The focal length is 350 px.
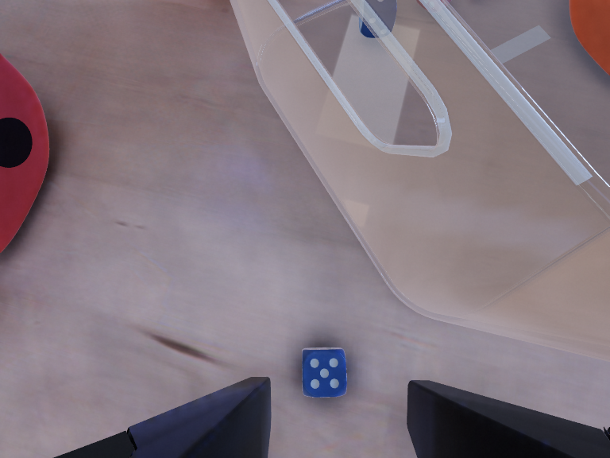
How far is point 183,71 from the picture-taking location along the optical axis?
15.5cm

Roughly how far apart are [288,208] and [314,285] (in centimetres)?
3.1

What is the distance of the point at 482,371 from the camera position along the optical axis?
0.122 meters

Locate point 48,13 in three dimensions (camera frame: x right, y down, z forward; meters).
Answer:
(-0.120, -0.100, 0.164)

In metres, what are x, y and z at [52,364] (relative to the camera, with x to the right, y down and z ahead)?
(-0.088, 0.047, 0.122)

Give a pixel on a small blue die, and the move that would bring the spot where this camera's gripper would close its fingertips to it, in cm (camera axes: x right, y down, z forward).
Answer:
(330,365), offset (0.1, 0.8, 3.6)

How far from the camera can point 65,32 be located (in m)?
0.161

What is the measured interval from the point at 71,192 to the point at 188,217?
4.8 centimetres

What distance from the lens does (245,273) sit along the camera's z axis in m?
0.131

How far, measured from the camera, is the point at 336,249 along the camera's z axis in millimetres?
133

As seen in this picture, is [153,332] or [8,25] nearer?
[153,332]

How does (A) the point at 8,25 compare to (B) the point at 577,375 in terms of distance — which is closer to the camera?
(B) the point at 577,375

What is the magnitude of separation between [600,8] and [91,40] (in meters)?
0.216

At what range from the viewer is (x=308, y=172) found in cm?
14.2

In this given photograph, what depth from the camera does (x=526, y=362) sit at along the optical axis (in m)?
0.123

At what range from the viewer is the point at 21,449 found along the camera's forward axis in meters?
0.115

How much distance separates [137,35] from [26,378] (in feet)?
0.481
